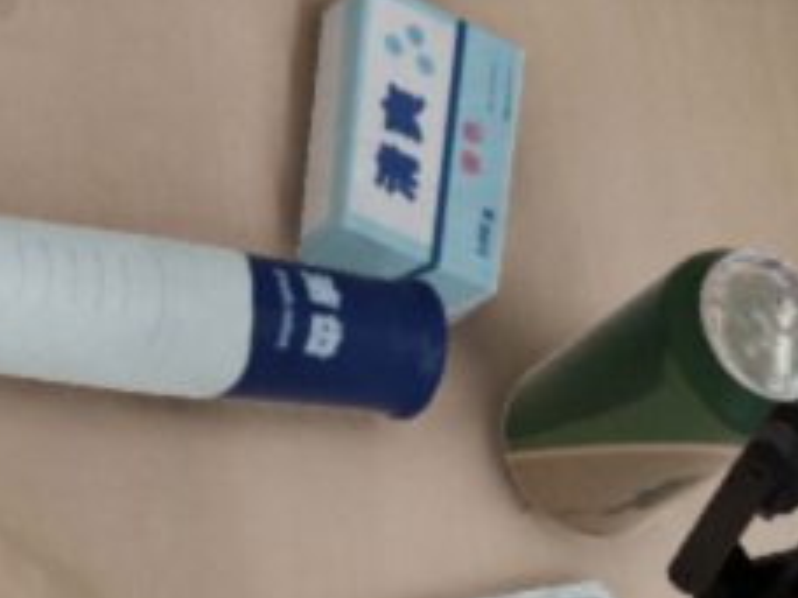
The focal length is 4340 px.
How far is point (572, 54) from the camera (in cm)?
154.2
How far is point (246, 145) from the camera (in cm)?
144.1
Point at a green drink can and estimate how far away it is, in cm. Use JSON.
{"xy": [589, 452], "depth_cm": 141.8}
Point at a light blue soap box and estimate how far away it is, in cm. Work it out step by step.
Position in the image: (386, 169)
Edge pixels: (311, 141), (510, 164)
Apparent size = sqrt((510 - 311)**2 + (164 - 141)**2) = 200 px
Actual size ~ 6.8 cm
Distance from the camera = focal length * actual size / apparent size = 4340 * 6.8 / 200 = 147.6 cm
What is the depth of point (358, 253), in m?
1.428
